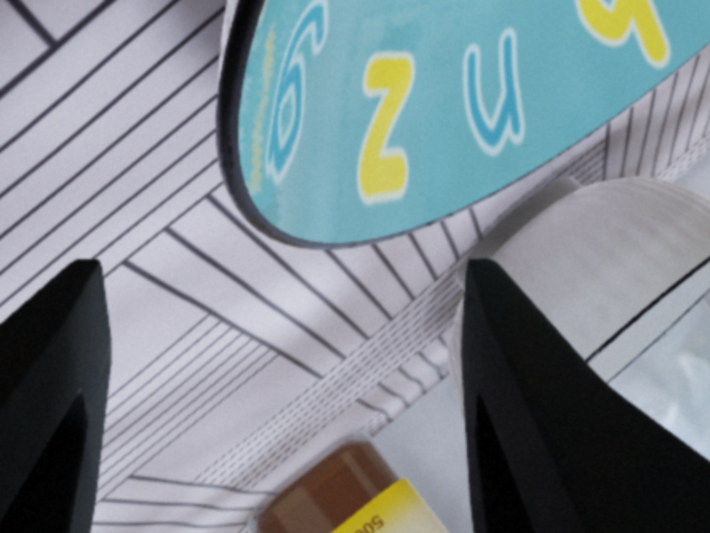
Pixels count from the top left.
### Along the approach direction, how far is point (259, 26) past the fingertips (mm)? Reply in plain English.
Ignoring sideways offset, point (259, 26) is ahead of the fingertips along the gripper's axis by 33mm.

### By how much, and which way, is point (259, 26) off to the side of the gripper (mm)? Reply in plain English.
With respect to the gripper tips, the lateral displacement of point (259, 26) is 4mm to the left.

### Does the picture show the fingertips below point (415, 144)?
Yes.

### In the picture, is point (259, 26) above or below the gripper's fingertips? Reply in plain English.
Point (259, 26) appears above the gripper's fingertips in the picture.

